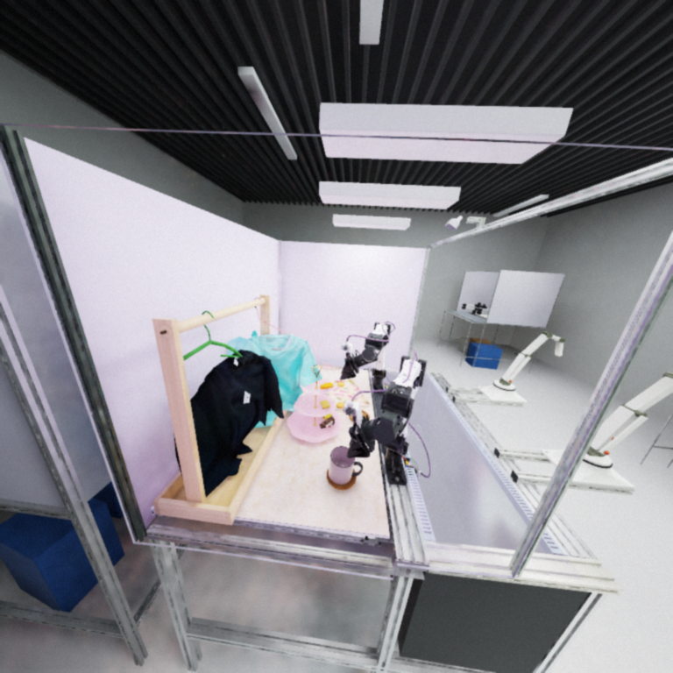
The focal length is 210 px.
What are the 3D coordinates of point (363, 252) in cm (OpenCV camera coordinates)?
(19.2, -60.2, 152.3)

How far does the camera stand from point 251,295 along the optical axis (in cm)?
121.2

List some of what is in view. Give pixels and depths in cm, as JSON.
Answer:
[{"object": "grey mug", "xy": [336, 460], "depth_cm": 82.7}, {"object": "black garment", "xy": [236, 404], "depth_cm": 77.4}, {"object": "wooden clothes rack", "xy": [179, 501], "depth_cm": 62.8}]

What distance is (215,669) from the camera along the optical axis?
911mm

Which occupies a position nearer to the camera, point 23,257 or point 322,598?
point 23,257

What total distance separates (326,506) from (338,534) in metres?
0.081

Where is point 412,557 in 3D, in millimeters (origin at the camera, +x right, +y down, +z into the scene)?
(211, 616, 590)

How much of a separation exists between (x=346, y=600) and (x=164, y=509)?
45.81 inches

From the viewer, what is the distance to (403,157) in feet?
1.667

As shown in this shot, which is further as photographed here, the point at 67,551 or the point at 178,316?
the point at 67,551

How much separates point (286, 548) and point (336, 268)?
58.35 inches

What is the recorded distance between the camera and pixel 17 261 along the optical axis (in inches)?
19.23

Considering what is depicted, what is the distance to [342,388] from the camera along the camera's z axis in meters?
1.384

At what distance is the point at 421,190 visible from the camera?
77.0cm

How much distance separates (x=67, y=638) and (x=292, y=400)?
146.9 centimetres

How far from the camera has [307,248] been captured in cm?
156.3

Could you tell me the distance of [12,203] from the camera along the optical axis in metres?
0.474

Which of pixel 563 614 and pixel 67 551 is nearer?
pixel 563 614
